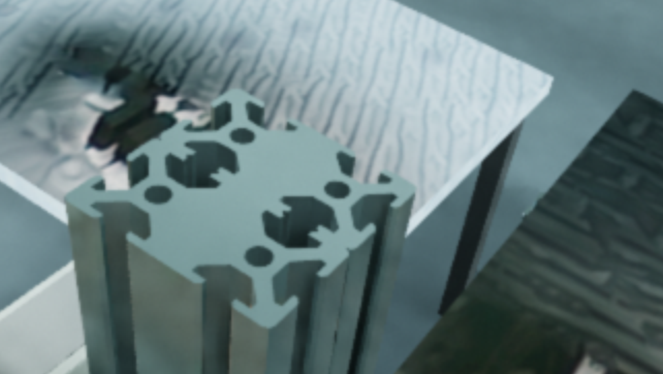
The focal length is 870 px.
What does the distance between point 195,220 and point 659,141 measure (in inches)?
26.79

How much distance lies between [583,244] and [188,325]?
519mm

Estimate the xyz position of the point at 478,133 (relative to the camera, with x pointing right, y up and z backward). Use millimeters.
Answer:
(167, 61, -984)

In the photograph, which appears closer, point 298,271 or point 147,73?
point 298,271

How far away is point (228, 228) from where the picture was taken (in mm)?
270

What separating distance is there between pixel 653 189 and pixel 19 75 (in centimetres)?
66.5

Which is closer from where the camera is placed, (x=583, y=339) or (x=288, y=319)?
(x=288, y=319)

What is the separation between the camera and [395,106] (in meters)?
1.004

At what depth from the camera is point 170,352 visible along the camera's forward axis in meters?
0.283

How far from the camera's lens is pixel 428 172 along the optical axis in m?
0.923

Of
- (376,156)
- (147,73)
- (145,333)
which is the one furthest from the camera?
(147,73)

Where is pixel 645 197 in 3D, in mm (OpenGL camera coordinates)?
(287, -9, -775)

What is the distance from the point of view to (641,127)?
856 millimetres

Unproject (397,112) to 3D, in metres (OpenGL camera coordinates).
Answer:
(0.076, 0.085, -0.996)

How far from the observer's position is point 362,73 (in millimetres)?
1046

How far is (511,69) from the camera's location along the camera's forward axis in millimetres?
1091

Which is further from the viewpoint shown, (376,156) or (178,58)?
(178,58)

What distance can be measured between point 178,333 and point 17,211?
1.268 metres

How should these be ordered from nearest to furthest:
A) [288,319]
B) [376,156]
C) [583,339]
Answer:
[288,319] < [583,339] < [376,156]

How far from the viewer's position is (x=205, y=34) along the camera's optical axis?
106.9cm

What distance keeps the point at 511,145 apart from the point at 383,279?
86.0 centimetres

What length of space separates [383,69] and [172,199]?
0.802m

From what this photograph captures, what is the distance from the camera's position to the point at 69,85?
3.168 ft
